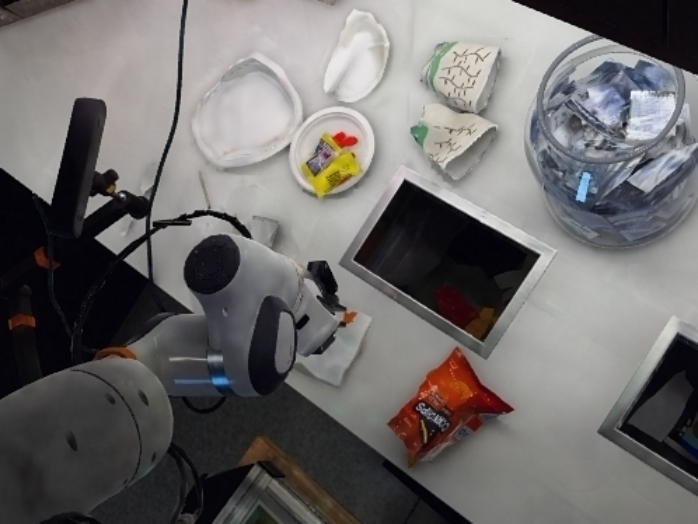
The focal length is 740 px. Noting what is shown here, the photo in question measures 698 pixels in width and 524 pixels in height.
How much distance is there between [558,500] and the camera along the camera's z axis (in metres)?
0.97

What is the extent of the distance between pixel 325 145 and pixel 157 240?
1.173 ft

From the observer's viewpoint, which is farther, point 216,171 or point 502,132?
point 216,171

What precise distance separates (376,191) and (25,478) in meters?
0.79

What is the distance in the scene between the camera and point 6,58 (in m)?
1.62

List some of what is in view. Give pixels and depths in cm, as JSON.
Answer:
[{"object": "small white plate", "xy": [353, 121], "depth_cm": 123.7}, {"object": "broken white dish", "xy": [352, 63], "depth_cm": 127.8}, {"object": "large white plate", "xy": [252, 111], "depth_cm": 132.2}, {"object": "red chips bag", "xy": [435, 416], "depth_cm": 99.5}, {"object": "large jar", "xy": [649, 189], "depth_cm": 84.9}]

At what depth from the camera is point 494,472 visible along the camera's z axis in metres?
1.01

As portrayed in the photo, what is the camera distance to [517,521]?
98.5 centimetres

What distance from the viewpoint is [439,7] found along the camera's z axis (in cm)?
124.1

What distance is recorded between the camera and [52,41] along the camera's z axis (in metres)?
1.58

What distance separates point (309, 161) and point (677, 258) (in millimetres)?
589

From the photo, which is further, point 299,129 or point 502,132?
point 299,129

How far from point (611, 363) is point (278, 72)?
72.0 cm

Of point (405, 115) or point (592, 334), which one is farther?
point (405, 115)

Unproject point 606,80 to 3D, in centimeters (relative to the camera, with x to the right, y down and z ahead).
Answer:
(32.4, -22.8, 93.9)

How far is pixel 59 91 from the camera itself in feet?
5.04

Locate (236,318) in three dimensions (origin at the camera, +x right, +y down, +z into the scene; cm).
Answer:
(-11.9, 6.1, 79.2)

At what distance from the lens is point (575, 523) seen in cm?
95.6
